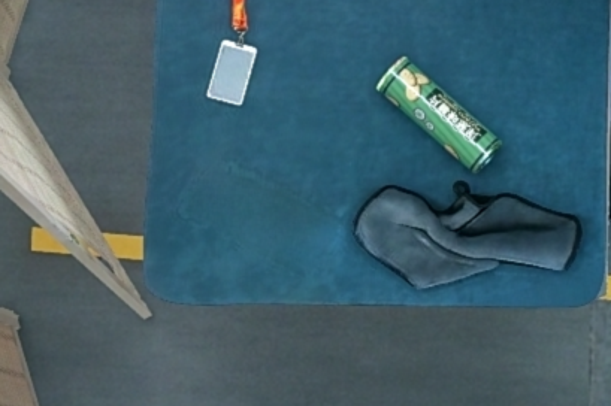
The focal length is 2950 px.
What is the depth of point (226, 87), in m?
4.547
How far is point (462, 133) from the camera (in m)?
4.475
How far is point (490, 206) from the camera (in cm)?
450.1
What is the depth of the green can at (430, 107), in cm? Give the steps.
Actual size ~ 20.0 cm
Edges: (391, 72), (489, 159)
Size in the image = sqrt((489 - 391)**2 + (159 - 72)**2) = 131 px
Depth = focal length * actual size / size in the image = 2950 * 20.0 / 131 = 450.4 cm
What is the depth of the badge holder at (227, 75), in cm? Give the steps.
Actual size ~ 11.3 cm
Edges: (223, 101), (243, 31)
Size in the image = sqrt((243 - 223)**2 + (101 - 31)**2) = 73 px
Depth = focal length * actual size / size in the image = 2950 * 11.3 / 73 = 456.6 cm
